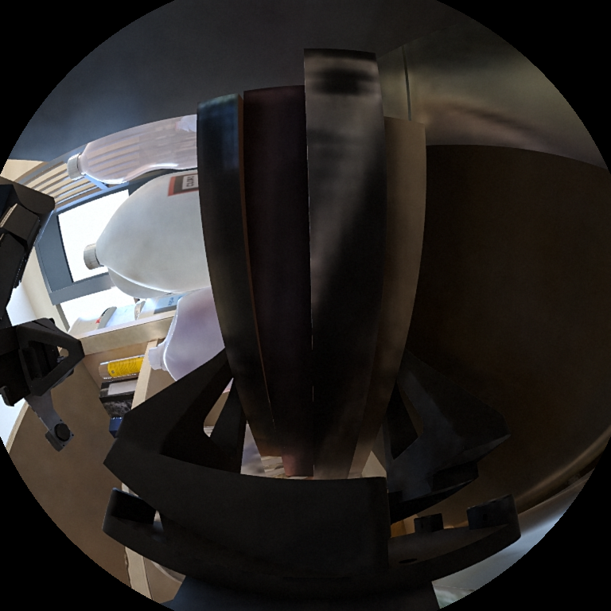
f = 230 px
the surface at 142,287 L/R of the gripper - Left.
gripper lateral delta to the surface at 282,74 - Left: 1.8 cm.
the surface at 430,274 horizontal side vs hand - Right.
forward distance from fingertips along the gripper's pointing direction to the surface at 142,287 - 11.4 cm.
